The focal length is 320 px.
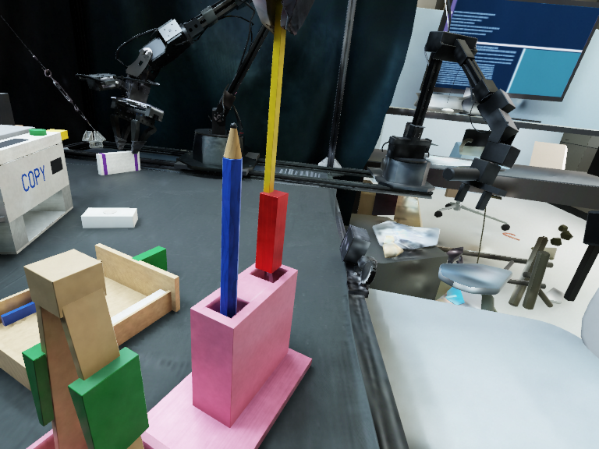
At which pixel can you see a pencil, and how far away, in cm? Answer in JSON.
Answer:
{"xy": [232, 249], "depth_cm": 19.1}

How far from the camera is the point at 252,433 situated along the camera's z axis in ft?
0.727

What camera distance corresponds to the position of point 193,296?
0.368 meters

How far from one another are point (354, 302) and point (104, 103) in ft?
3.293

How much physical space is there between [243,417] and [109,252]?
0.788ft

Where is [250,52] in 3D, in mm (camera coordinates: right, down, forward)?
(-120, -422, 795)

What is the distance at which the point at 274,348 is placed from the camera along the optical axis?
26.1 centimetres

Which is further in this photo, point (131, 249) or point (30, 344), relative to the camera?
point (131, 249)

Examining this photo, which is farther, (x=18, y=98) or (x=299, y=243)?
(x=18, y=98)

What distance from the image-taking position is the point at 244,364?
217 mm

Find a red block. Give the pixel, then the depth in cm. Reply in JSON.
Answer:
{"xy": [265, 251], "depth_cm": 23.9}

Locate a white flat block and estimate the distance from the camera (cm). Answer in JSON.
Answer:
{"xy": [97, 220], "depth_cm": 49.5}

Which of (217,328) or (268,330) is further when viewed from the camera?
(268,330)

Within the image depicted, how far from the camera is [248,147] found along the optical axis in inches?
43.73

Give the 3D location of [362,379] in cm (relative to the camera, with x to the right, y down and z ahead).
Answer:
(5.5, 13.5, 28.2)

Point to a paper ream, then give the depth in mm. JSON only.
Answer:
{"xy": [106, 164], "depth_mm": 750}

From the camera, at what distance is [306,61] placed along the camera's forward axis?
928mm

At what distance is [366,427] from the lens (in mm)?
243

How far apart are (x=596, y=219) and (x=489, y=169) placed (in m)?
0.430

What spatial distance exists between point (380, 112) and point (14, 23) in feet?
3.173

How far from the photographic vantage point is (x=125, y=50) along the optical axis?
926 mm
